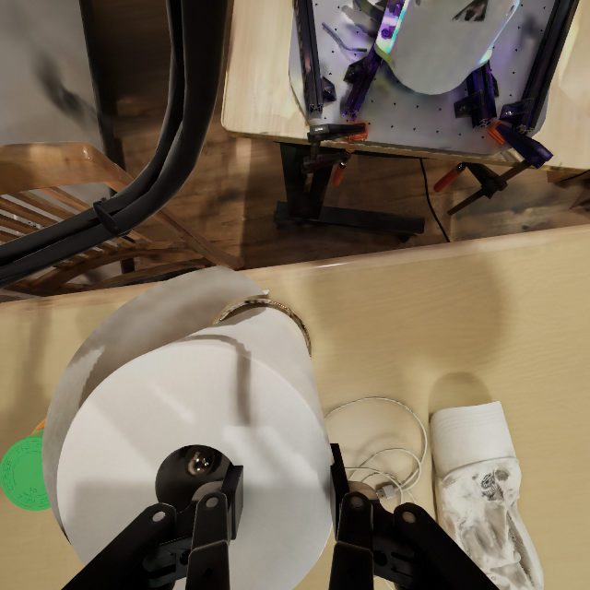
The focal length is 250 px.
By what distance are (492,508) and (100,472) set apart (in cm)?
51.2

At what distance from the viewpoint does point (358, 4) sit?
433 mm

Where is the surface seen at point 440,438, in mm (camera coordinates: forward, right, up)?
(386, 224, -221)

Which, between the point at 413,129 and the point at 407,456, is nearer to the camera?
the point at 407,456

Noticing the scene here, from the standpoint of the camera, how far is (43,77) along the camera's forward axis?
873 millimetres

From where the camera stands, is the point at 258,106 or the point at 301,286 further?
the point at 258,106

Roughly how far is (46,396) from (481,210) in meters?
1.595

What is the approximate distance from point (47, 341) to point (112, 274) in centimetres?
74.1

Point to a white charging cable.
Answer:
[383, 492]

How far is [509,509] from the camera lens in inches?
14.37

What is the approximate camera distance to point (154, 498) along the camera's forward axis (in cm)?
12.4

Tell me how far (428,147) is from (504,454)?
496 millimetres

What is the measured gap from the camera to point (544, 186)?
1168mm

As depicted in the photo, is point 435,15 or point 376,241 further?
point 376,241

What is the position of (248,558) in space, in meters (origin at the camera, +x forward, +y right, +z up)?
(0.125, -0.023, -0.131)

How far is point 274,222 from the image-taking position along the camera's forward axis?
46.53 inches

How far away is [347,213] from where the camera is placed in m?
1.089

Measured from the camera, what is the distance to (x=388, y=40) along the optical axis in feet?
1.319
